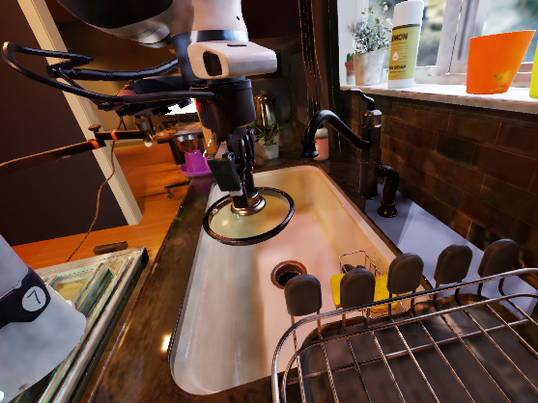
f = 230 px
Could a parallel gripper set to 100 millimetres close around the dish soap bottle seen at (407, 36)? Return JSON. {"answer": true}
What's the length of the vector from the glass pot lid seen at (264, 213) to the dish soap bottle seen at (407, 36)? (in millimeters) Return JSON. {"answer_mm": 508}
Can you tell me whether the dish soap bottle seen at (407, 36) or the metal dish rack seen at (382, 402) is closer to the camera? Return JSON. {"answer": "metal dish rack"}
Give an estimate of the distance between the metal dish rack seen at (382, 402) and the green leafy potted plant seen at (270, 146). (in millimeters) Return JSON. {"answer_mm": 855}
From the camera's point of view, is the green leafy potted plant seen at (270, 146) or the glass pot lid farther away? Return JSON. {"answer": "green leafy potted plant"}
